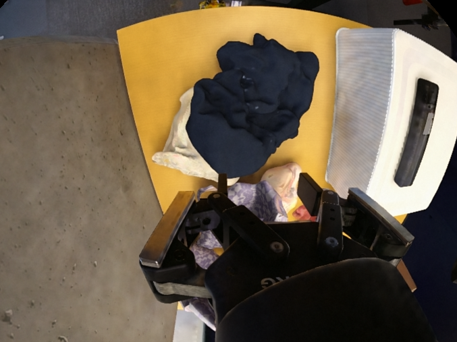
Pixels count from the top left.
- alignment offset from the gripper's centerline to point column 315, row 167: 19 cm to the right and 8 cm down
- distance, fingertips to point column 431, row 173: 44 cm
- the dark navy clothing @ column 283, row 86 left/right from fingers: 5 cm to the right
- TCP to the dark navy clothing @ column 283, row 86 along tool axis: 15 cm
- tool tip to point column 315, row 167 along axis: 26 cm
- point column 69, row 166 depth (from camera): 20 cm
